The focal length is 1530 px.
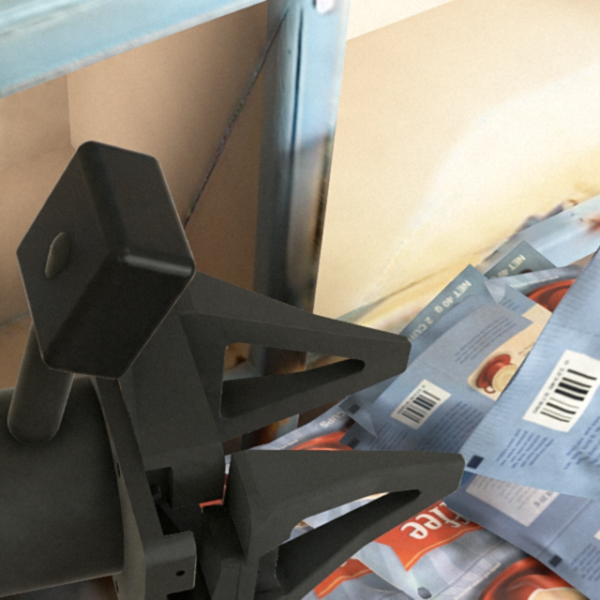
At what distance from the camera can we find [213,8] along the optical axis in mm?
761

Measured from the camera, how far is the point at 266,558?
1.403 ft

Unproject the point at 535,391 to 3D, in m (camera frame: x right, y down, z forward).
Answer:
(0.079, 0.030, 0.511)

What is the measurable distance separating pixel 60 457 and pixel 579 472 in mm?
210

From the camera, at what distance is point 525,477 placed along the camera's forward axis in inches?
21.20

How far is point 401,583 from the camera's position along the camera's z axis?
683 millimetres

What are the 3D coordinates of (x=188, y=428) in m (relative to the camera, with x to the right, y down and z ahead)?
(-0.030, 0.034, 0.408)

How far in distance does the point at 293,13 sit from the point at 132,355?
466mm

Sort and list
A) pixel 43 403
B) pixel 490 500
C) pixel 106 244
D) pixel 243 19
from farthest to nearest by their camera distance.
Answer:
pixel 243 19
pixel 490 500
pixel 43 403
pixel 106 244

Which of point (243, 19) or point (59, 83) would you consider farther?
point (59, 83)

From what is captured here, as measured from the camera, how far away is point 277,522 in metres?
0.400

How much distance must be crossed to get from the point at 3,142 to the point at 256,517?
0.788m

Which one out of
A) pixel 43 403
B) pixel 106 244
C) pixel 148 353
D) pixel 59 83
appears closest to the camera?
pixel 106 244

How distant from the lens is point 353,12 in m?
1.263

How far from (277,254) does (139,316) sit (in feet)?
1.901

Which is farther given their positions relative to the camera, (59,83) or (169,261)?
(59,83)

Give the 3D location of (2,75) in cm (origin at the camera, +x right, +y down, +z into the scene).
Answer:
(-13.8, -10.4, 71.1)

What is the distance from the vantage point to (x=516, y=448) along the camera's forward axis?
1.729 feet

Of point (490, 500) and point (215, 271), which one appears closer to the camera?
point (490, 500)

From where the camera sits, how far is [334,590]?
0.672 metres

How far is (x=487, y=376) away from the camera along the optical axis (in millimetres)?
789

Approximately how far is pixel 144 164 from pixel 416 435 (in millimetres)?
418

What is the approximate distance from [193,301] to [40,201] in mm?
716
